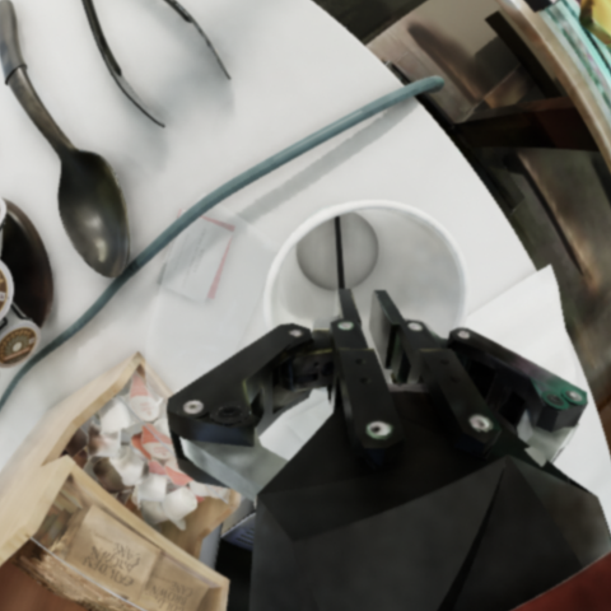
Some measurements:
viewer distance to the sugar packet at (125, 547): 16.7 cm
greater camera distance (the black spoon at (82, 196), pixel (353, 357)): The black spoon at (82, 196)
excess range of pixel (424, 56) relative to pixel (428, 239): 74.5 cm
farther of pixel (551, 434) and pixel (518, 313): Pixel (518, 313)
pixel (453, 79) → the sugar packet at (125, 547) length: 131.1 cm
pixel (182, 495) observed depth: 29.3 cm
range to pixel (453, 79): 92.1 cm
